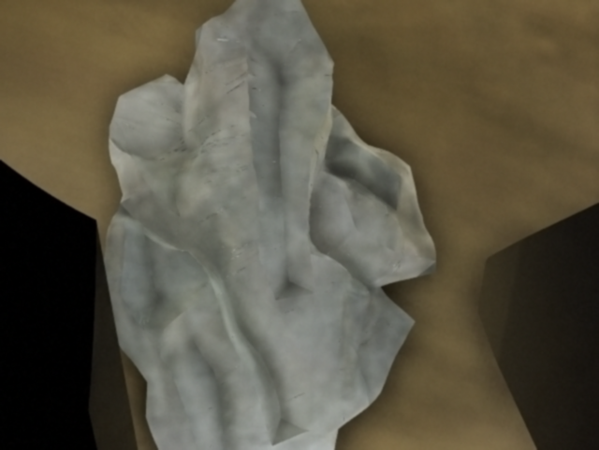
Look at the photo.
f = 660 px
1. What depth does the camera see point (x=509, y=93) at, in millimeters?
139 mm
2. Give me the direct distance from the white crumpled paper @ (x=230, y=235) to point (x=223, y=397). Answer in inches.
1.1 in
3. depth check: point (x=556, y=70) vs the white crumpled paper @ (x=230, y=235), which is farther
Point (x=556, y=70)
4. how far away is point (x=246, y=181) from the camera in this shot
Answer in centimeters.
9.6 cm
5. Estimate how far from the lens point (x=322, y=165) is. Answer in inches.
4.2 in
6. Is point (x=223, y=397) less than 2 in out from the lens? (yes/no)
No
